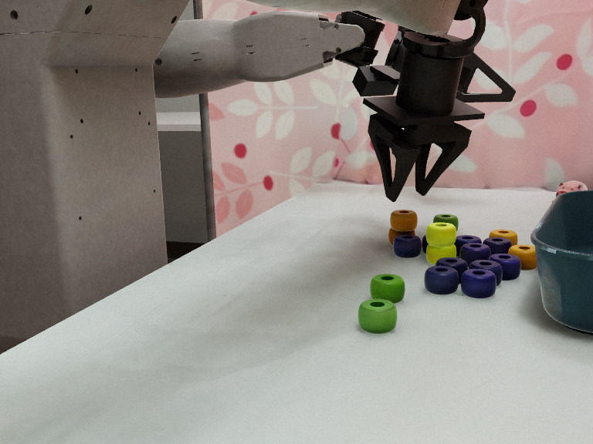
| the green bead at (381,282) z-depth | 0.526 m |
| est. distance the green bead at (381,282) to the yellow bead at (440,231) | 0.119 m |
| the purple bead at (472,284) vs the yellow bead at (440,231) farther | the yellow bead |
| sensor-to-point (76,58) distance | 0.586 m |
